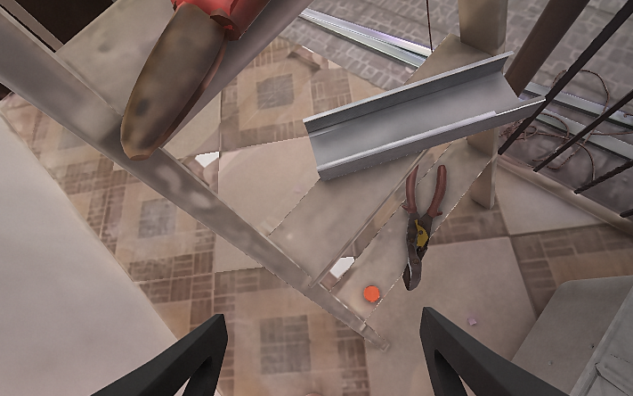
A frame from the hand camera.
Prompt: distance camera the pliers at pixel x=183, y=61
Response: roughly 125 mm

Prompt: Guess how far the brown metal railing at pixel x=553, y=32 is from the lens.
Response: roughly 437 mm

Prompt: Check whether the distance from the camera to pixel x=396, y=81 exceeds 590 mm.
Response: yep

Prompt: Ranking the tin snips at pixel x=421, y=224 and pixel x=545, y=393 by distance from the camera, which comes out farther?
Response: the tin snips at pixel x=421, y=224

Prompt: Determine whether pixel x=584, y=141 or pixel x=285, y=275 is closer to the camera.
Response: pixel x=285, y=275

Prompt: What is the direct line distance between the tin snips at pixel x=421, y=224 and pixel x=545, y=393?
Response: roughly 470 mm

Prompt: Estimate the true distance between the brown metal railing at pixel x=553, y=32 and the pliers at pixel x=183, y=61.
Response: roughly 578 mm

